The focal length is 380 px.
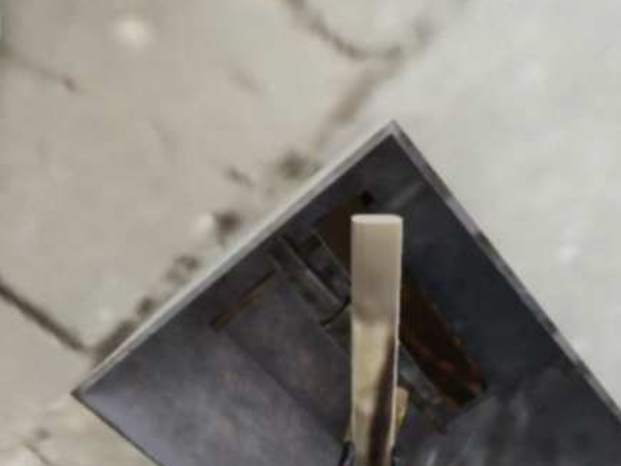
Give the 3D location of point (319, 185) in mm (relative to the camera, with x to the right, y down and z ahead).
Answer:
(2, -11, 82)

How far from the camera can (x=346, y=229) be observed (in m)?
0.13

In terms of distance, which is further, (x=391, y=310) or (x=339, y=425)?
(x=339, y=425)

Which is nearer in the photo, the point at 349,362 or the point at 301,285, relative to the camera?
the point at 301,285

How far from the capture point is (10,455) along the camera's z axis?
19.7 centimetres

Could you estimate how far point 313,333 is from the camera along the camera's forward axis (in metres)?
0.16

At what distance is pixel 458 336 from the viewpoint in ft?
0.50

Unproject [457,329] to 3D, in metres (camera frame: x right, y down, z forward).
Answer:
(0.063, 0.040, 0.152)

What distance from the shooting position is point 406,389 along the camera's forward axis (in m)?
0.15

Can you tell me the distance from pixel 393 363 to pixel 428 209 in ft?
0.23

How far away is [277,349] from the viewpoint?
0.17 metres

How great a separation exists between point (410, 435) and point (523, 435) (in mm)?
52

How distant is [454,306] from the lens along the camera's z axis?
149mm

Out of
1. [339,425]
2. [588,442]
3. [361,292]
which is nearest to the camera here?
[361,292]

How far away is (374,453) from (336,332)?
48 millimetres

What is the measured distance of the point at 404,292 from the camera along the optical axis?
0.445 ft
